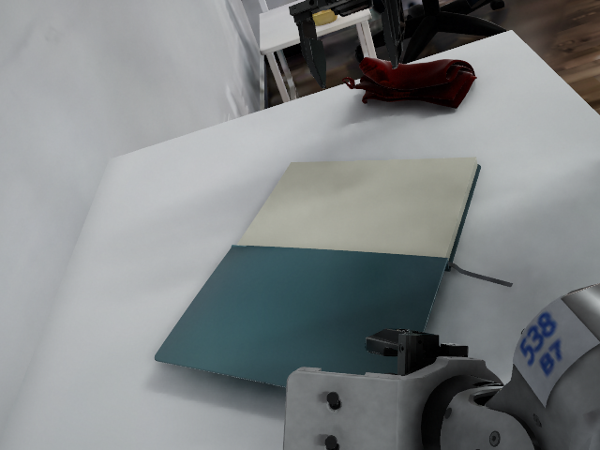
Can you tell how far the teal notebook near (359, 219) is from the camera in cm?
approx. 55.7 centimetres
How far from the teal notebook near (359, 219) is the white furniture near (285, 30) in cm?
approx. 160.5 centimetres
From where this photo was taken, how far away is the dark red cloth near (459, 75) in cm?
approx. 68.9 centimetres
Which has the larger depth value, the spot at (147, 142) or the white furniture near (285, 30)?
the white furniture near (285, 30)
Quick sanity check: the spot at (522, 384) more than 30 centimetres out from the camera? Answer yes or no.
no
